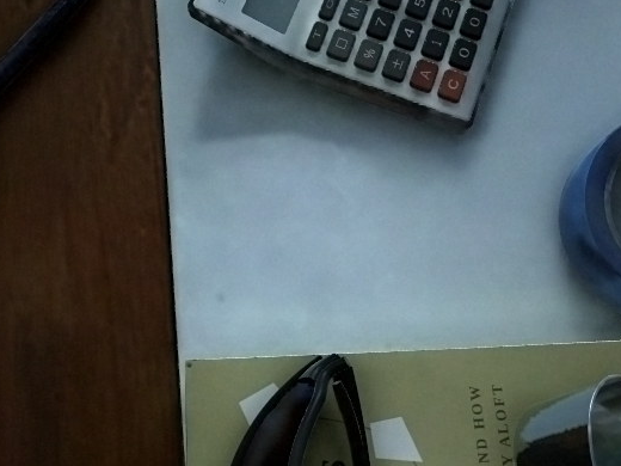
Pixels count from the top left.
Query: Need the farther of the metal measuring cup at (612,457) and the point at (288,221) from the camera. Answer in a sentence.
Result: For the metal measuring cup at (612,457) versus the point at (288,221), the deeper object is the point at (288,221).
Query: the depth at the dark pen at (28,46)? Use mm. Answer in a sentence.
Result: From where the picture was taken, the dark pen at (28,46) is about 313 millimetres away.
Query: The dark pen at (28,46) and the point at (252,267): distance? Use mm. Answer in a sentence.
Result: The 3D distance between the dark pen at (28,46) and the point at (252,267) comes to 152 millimetres.
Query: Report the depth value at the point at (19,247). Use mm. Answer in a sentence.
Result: The point at (19,247) is at a depth of 294 millimetres.
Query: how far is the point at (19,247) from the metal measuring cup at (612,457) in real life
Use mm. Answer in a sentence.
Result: The direct distance between the metal measuring cup at (612,457) and the point at (19,247) works out to 259 millimetres.
